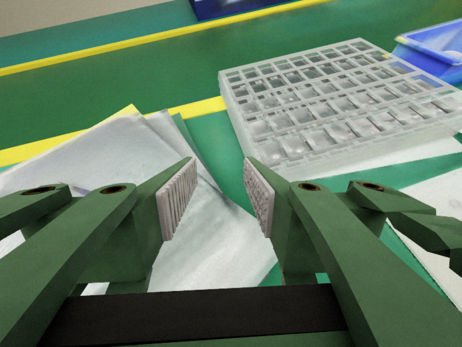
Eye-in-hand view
(1) Quick one: gripper-relative move to the white paper seen at (449, 142), all three components?
1: 296 millimetres to the right, then 16 millimetres up, then 61 millimetres forward
2: 296 millimetres to the left, then 16 millimetres up, then 61 millimetres forward
Solution: 1: 296 millimetres to the right, then 16 millimetres up, then 61 millimetres forward
(2) What left/right and up/down correction puts the surface at (5, 175) dead ahead of the jaws?
1: 256 millimetres to the right, then 19 millimetres down
2: 256 millimetres to the left, then 19 millimetres down
Solution: 2: 256 millimetres to the left, then 19 millimetres down
(3) is the surface at (115, 105) left of the jaws
1: No
2: Yes
Solution: 2: Yes
